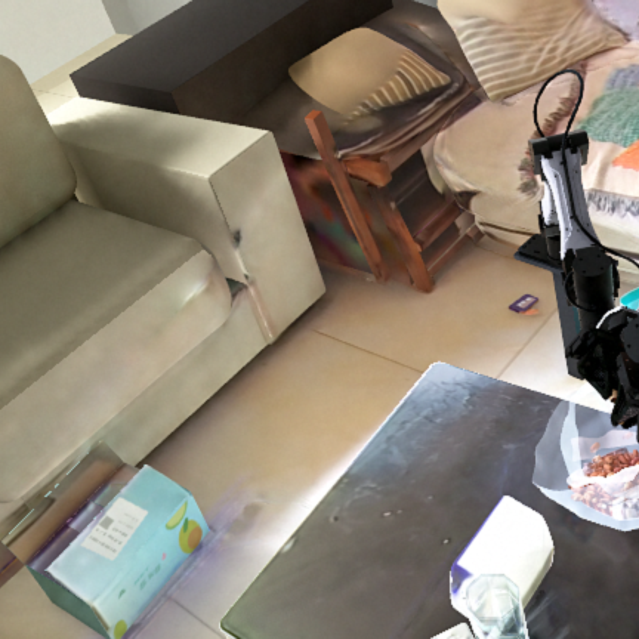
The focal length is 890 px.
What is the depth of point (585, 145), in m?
1.459
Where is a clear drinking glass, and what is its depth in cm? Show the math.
Location: (484, 593)
Opposite edges: (465, 606), (521, 606)
Size in the image = 521 − 465 = 56 px
Real size ≈ 6.5 cm
Distance from the camera = focal length × real size ÷ size in the image = 890 × 6.5 ÷ 56 = 103.3 cm
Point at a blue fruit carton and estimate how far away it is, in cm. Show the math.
Location: (164, 519)
Opposite edges: (51, 600), (159, 472)
Size in the image = √((159 − 51)² + (600 − 472)²) = 167 px
Real size ≈ 35.4 cm
Distance from the camera = focal length × real size ÷ size in the image = 890 × 35.4 ÷ 167 = 188.7 cm
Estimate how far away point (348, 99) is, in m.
2.401
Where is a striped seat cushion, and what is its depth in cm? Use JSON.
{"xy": [339, 65], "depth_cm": 249.6}
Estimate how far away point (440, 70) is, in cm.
236.7
